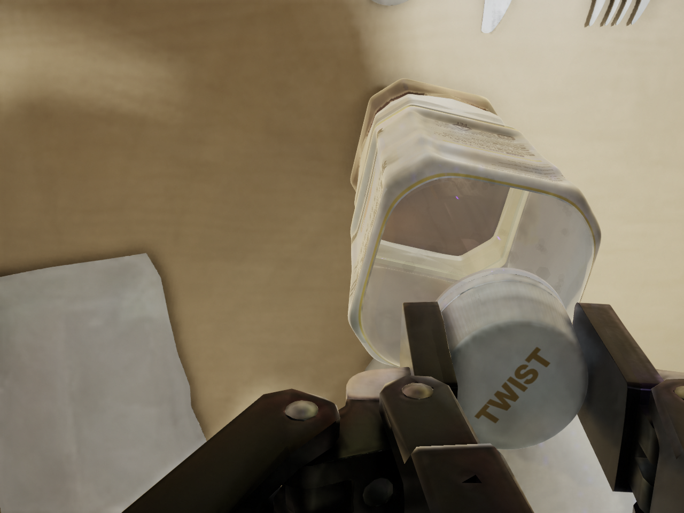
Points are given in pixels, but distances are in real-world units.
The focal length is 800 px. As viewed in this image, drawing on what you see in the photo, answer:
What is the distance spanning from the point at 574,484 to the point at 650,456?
0.471 ft

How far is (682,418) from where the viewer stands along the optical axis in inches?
4.67

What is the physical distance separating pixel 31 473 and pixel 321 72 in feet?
0.912

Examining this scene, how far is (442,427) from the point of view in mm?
116

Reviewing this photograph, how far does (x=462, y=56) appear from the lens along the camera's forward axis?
0.370 m

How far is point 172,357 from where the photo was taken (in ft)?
1.393

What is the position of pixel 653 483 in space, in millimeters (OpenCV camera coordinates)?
(50, 37, 129)

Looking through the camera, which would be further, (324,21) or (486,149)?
(324,21)

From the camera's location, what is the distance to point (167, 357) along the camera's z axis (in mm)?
425

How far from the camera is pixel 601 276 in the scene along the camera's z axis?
1.338 ft

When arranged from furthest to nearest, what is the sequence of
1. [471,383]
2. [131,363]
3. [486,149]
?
[131,363] → [486,149] → [471,383]

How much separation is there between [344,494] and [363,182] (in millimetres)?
167

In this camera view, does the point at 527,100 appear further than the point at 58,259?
No

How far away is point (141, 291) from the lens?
41.2cm

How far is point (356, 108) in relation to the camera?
0.379 meters

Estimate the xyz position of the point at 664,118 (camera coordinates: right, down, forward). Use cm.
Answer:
(15.2, -6.5, 37.9)

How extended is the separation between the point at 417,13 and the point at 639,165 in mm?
130

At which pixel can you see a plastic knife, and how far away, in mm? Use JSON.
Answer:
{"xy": [491, 14], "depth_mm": 361}
